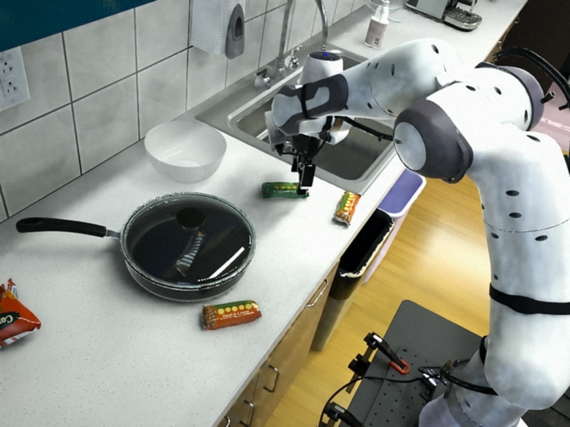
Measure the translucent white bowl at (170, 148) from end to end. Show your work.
Real size ~ 20.4 cm
Endpoints: (144, 145), (223, 158)
Size in pixels = sqrt((223 - 144)**2 + (158 - 145)**2) = 80 px
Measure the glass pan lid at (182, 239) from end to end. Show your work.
Real size ~ 27.5 cm
Endpoints: (120, 239), (255, 239)
Size in pixels = 255 - 120 = 135 px
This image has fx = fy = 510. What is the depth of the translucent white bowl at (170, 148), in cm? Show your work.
Distance = focal length * real size / size in pixels = 510 * 20.4 / 80 = 130.1 cm
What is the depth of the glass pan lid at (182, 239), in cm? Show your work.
Distance = focal length * real size / size in pixels = 510 * 27.5 / 135 = 103.9 cm
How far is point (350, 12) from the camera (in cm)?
235.1
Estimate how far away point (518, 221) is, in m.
0.626
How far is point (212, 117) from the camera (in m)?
1.514
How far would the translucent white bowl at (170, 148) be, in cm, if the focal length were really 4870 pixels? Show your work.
Distance = focal length * real size / size in pixels = 4870 * 20.4 / 80 = 1241.8 cm
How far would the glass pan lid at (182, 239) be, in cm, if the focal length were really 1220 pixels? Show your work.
Distance = focal length * real size / size in pixels = 1220 * 27.5 / 135 = 248.5 cm
